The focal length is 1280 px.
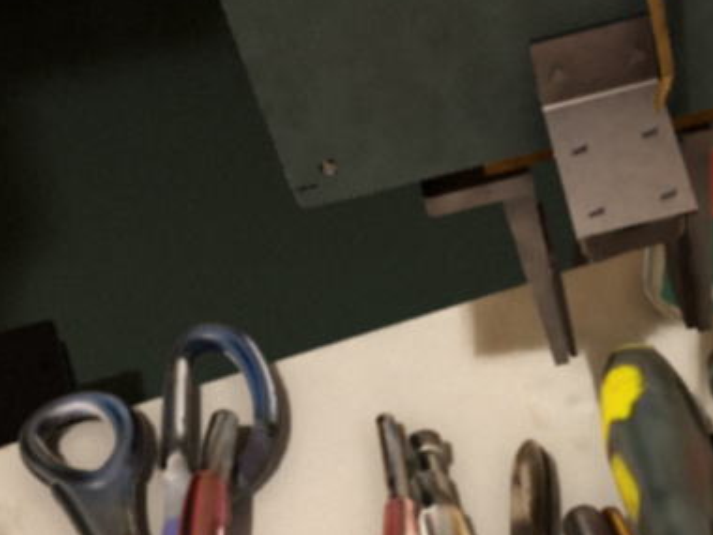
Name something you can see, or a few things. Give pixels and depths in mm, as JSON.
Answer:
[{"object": "silver locking pliers", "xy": [441, 532], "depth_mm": 365}, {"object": "black yellow screwdriver", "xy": [663, 498], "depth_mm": 348}]

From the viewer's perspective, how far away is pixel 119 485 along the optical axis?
0.39 meters

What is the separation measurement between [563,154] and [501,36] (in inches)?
1.17

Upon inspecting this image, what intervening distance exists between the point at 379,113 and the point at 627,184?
0.192 feet

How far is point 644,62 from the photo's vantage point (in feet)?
0.94

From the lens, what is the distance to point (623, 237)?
28.6 centimetres

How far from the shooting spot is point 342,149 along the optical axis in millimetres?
300

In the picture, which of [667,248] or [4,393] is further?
[4,393]

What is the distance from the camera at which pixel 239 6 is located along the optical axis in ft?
0.90

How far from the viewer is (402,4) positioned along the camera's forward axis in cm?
27.7

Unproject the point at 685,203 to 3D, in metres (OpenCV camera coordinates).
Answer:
(0.072, -0.014, 0.277)

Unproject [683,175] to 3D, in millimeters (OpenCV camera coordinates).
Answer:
(72, -20, 279)

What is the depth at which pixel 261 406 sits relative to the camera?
16.16 inches

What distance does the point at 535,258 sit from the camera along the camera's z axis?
0.34 meters

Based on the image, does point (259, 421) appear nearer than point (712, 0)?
No

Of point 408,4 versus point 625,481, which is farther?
point 625,481

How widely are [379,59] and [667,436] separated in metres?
0.15
